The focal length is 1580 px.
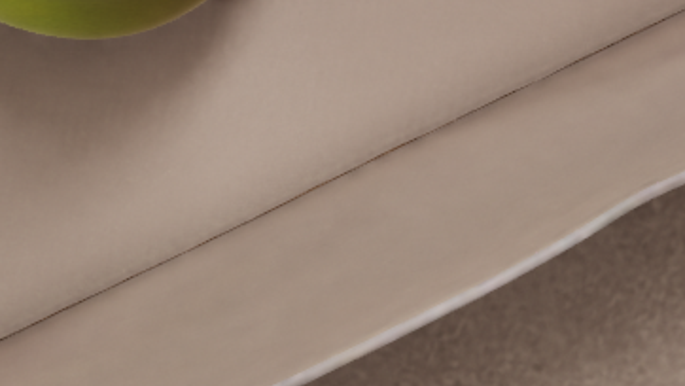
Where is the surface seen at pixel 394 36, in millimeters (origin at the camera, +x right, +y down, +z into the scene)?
(10, -30, 301)

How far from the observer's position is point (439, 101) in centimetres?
30.4

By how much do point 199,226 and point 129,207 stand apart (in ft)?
0.04

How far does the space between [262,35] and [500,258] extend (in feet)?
0.37

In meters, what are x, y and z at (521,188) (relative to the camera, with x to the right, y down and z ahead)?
(0.026, -0.001, 0.228)

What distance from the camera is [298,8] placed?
0.30 metres

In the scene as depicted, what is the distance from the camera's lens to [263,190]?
300mm

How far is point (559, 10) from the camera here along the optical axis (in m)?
0.31

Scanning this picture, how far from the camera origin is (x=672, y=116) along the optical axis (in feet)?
0.75

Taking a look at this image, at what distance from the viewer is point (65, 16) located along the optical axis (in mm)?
250

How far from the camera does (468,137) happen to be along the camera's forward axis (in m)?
0.28

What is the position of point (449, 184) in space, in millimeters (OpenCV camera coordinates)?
(17, -1, 252)

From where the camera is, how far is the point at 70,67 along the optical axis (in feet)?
0.96

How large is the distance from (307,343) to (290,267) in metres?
0.05

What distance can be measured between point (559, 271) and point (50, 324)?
0.325 feet

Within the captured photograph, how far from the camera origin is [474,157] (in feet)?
0.86
